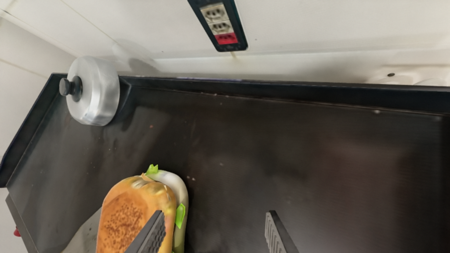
pointing at the round metal lid @ (96, 95): required horizontal and vertical move
Use mm.
271 millimeters left and 114 millimeters up
The spot at (200, 52): how far in front of the fingers, along the direction the hand points? Use mm.
250 millimeters
What left-right and up-down translation of the end effector aligns it with the spot at (318, 179), leaving depth alone? Use mm.
118 millimeters right and 9 millimeters up
how far left-right is the spot at (194, 250) relative to the hand
Use mm.
36 millimeters left
vertical distance from gripper axis to the wall socket @ (219, 19) (gripper frame)? Use mm.
234 millimeters up
In which direction and by how much should the end effector translate sideways to align with the spot at (200, 52)? Use mm.
52 millimeters left
If the end effector travels 100 millimeters straight along where it's pointed, does it stop short of the wall socket @ (219, 19)? Return a boolean.
true
